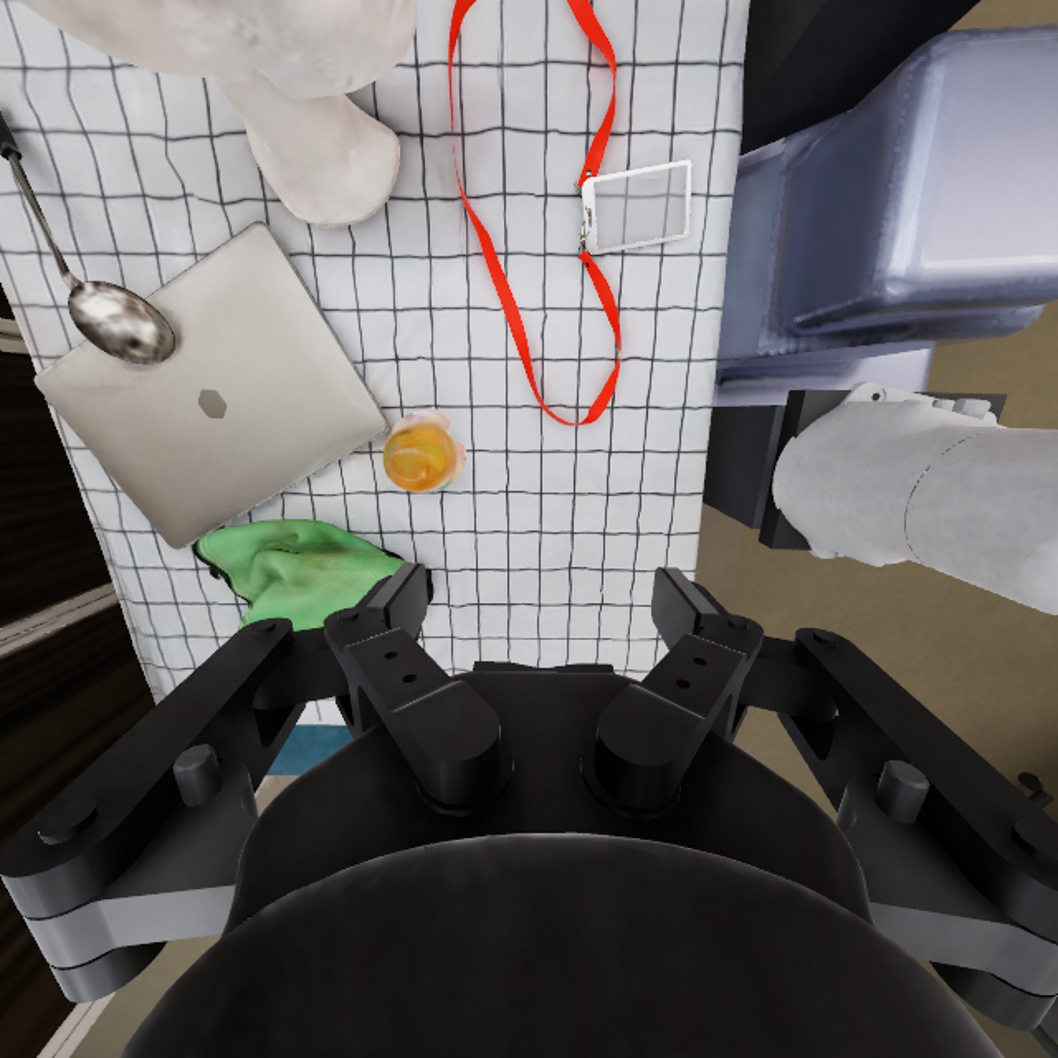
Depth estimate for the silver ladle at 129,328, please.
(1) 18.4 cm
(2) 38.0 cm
2
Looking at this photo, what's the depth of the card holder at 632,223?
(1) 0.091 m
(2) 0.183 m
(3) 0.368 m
3
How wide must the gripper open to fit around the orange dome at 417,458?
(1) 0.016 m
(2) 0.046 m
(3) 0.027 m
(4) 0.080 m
4
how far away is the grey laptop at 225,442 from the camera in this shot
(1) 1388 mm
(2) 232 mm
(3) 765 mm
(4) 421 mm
4
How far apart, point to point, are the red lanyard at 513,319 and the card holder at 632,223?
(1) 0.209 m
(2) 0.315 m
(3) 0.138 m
3
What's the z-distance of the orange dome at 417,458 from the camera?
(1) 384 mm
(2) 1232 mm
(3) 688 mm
1
